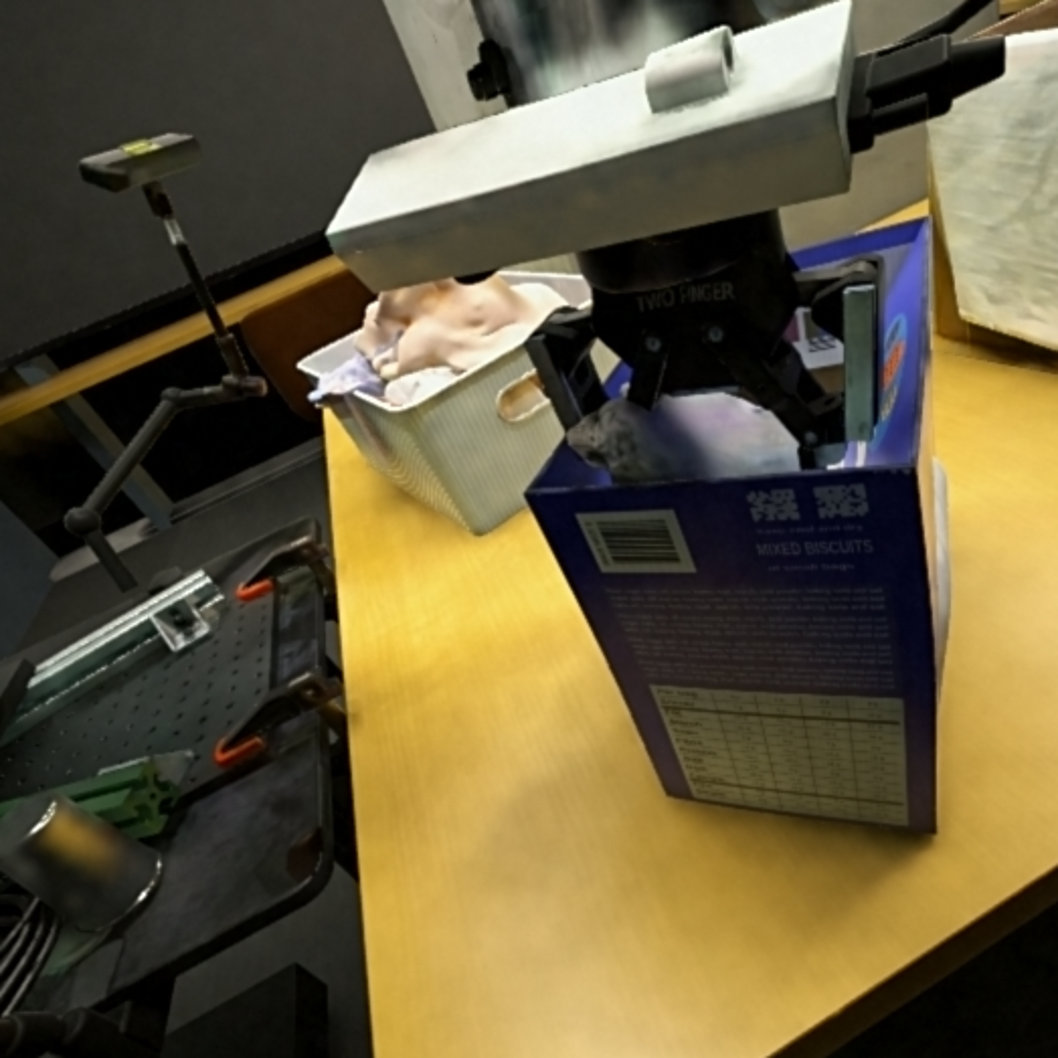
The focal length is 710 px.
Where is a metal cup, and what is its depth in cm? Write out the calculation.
Location: (39, 834)
Endpoints: (12, 809), (138, 906)
Size in pixels = √((138 - 12)² + (906 - 809)²) = 159 px
Physical size ≈ 10.5 cm
Depth = focal length × physical size / size in pixels = 710 × 10.5 / 159 = 46.9 cm
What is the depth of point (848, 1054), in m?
0.93
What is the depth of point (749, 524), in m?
0.27
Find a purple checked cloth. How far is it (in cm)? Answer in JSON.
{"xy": [334, 387], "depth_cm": 77.5}
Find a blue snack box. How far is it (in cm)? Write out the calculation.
Location: (822, 646)
Endpoints: (540, 530), (936, 524)
Size in pixels = √((936 - 540)² + (530 - 524)²) = 396 px
Physical size ≈ 16.1 cm
Depth = focal length × physical size / size in pixels = 710 × 16.1 / 396 = 28.9 cm
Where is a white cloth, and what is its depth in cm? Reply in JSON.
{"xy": [1046, 243], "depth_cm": 59.3}
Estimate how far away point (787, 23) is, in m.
0.15
